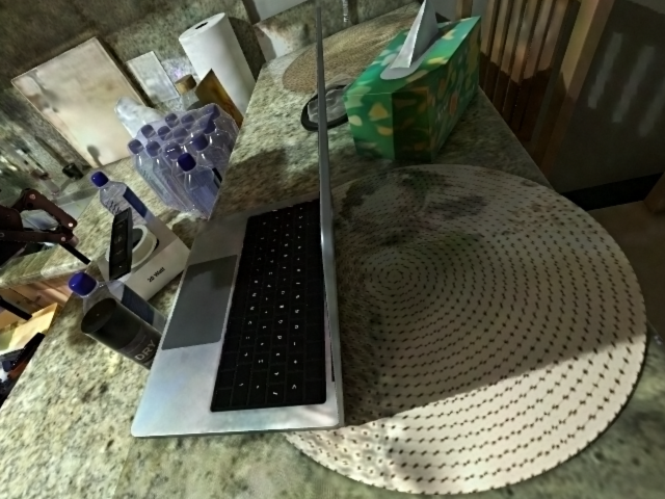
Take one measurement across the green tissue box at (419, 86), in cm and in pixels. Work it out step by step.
True size ~ 14.9 cm
Edges: (376, 59), (462, 113)
Apparent size = sqrt((462 - 376)**2 + (113 - 59)**2) = 102 px
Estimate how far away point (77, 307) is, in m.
0.747
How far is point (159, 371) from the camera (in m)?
0.364
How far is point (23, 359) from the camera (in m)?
0.852
